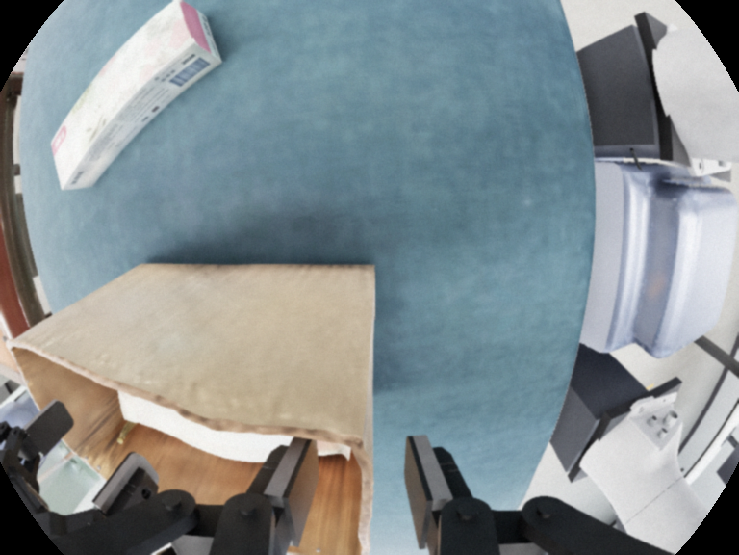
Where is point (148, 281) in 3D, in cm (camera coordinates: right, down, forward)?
(-16.8, 0.3, 17.1)

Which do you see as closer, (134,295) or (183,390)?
(183,390)

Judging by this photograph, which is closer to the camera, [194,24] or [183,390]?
[183,390]

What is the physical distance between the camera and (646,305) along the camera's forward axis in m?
0.241

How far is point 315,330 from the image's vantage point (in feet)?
0.376

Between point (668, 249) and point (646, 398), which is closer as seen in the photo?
point (668, 249)

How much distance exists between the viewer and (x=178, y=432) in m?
0.132

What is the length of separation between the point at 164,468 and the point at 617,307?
1.699ft

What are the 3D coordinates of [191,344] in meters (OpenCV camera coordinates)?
(-0.070, 0.026, 0.095)

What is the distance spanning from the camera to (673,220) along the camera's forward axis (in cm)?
18.0

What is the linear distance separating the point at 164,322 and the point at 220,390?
72mm

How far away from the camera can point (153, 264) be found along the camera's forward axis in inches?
8.14

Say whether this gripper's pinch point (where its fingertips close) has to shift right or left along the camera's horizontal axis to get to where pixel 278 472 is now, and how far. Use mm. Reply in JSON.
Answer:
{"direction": "left", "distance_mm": 22}

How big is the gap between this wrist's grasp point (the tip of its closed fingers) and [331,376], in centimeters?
3.6

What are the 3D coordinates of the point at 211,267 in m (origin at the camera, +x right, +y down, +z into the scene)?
(-0.125, -0.008, 0.201)

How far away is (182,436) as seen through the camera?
134 millimetres

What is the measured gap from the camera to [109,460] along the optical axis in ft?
0.420

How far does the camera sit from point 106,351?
0.266ft

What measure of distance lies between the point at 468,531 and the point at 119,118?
293 millimetres

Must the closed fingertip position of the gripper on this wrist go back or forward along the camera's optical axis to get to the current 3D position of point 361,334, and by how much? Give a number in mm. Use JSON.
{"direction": "forward", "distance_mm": 29}

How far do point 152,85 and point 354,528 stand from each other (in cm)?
32.7

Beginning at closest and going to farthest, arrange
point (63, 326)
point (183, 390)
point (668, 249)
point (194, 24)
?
point (183, 390) < point (63, 326) < point (194, 24) < point (668, 249)

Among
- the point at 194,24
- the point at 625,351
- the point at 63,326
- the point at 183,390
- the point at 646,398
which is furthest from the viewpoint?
the point at 625,351

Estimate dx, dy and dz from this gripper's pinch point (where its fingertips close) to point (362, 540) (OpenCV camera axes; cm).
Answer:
(0.0, 4.8, 0.2)

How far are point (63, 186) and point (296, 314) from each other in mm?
270

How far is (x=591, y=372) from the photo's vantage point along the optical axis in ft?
1.217

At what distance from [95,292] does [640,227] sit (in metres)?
0.556
